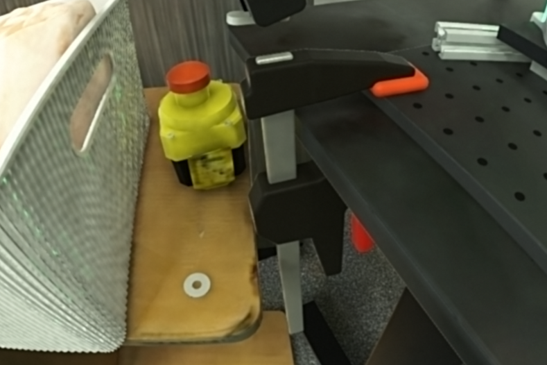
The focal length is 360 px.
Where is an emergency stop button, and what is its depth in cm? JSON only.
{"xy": [190, 131], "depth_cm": 26.1}
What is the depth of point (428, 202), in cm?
14.9
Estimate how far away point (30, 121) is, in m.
0.116
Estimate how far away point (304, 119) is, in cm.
19.6
